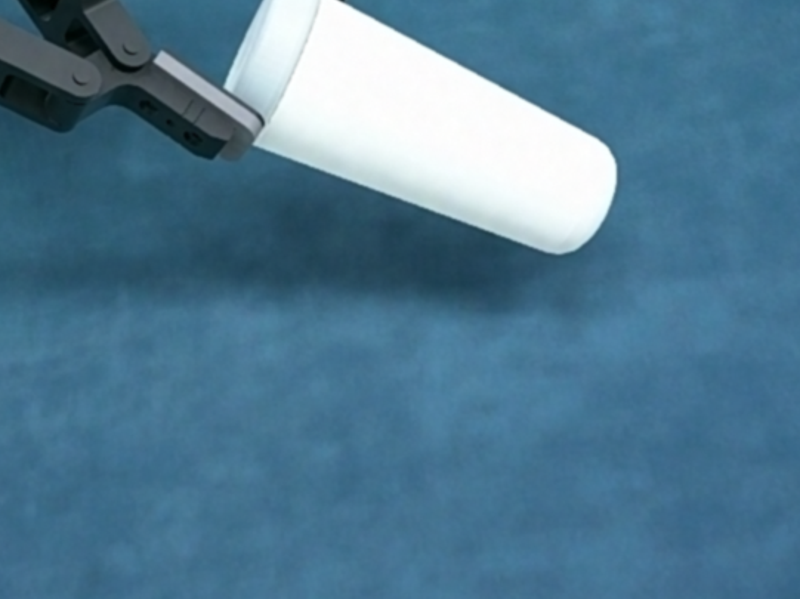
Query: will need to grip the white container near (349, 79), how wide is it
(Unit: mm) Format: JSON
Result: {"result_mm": 44}
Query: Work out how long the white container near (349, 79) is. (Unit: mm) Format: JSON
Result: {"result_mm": 106}
